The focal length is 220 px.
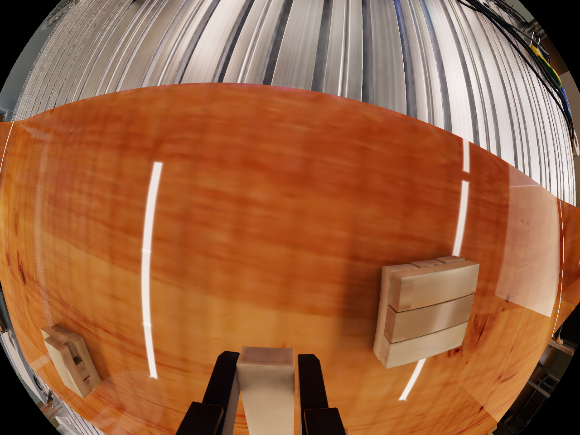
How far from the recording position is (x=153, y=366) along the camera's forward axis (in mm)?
150

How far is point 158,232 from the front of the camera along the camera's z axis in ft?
0.481

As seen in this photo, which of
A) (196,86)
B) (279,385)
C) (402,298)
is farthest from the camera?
(196,86)

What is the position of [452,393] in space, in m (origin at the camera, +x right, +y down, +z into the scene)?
(0.203, 0.218, 0.151)

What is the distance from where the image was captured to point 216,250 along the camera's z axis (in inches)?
5.78

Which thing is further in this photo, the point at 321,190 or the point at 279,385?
the point at 321,190

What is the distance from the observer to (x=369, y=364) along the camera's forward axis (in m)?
0.149

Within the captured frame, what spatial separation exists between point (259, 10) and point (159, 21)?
0.120 meters

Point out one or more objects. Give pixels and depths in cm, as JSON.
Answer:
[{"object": "long block", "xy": [275, 409], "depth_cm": 7.3}]

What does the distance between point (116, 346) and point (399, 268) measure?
0.281m

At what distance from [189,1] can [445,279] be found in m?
0.381

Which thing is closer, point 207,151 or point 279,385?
point 279,385

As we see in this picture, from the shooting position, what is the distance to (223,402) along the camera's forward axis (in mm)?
52

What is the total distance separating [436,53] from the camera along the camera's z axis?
150 mm

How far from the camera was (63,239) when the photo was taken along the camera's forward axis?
0.147 meters

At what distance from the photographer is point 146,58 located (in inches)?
5.63

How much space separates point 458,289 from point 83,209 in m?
0.333

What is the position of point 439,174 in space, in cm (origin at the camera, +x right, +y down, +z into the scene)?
(12.1, -3.5, 14.5)
